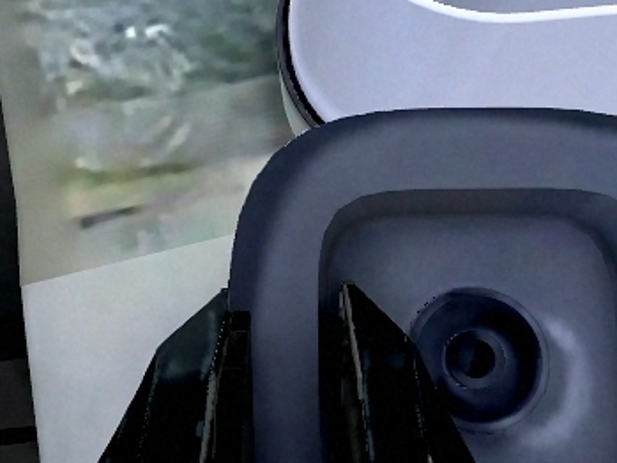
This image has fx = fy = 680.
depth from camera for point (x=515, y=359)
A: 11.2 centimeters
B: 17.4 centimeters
A
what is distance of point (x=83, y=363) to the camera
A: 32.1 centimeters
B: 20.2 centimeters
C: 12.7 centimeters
B
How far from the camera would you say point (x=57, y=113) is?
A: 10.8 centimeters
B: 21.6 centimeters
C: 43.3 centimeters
B
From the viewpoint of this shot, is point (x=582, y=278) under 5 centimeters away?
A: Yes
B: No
B
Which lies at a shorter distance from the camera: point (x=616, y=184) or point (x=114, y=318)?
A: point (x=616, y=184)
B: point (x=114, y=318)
A
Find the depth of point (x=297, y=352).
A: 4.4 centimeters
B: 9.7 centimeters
B
